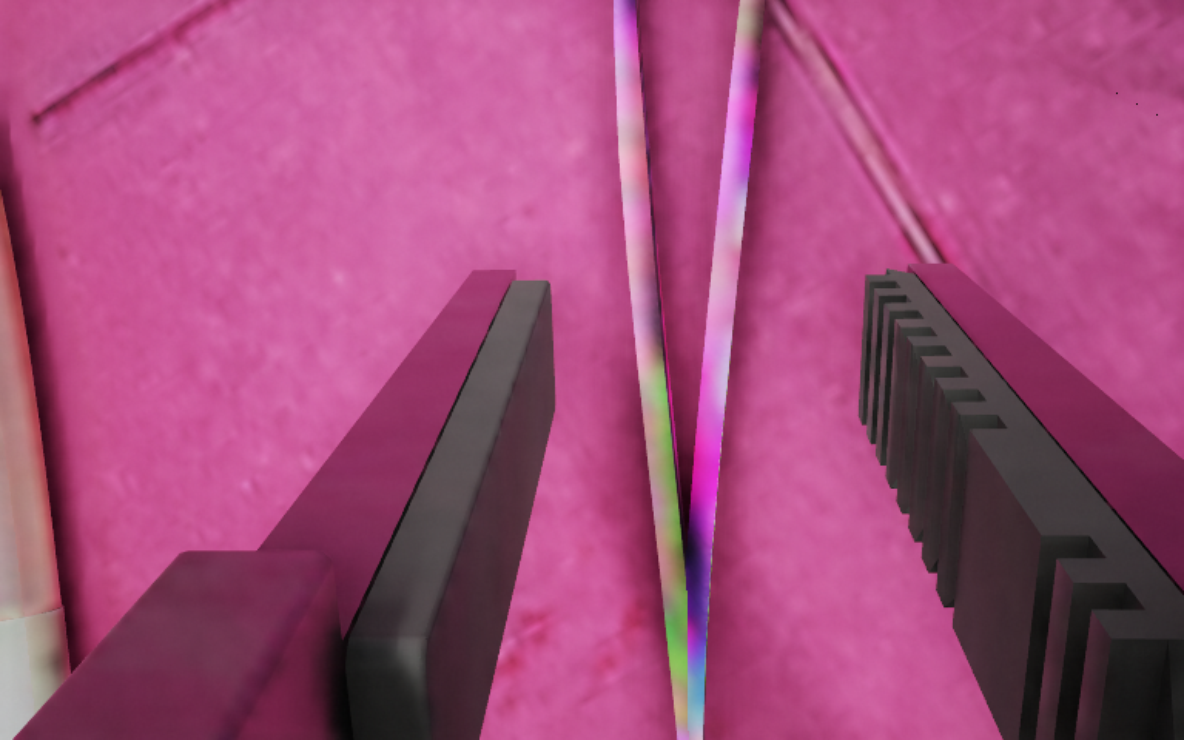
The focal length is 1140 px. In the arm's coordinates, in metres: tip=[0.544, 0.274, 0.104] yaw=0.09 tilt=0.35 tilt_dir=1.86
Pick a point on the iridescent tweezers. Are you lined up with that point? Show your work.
Iridescent tweezers: at (682, 595)
Where the gripper would land: (714, 347)
Error right in the image ≈ -0.004 m
Error up in the image ≈ -0.024 m
Image right, in the arm's axes = (cos(yaw), sin(yaw)) = (cos(0.09), sin(0.09)) = (0.996, 0.090)
Image up, in the arm's axes = (-sin(yaw), cos(yaw)) = (-0.090, 0.996)
Move = error right × image right + error up × image up = -0.004 × (0.996, 0.090) + (-0.024) × (-0.090, 0.996) = (-0.002, -0.024) m
Target = tip + move = (0.544, 0.274) + (-0.002, -0.024) = (0.542, 0.250) m
Distance to move = √((-0.002)² + (-0.024)²) = 0.024 m
Lined up (within 0.02 m)? 0.024 ≥ 0.02, so no
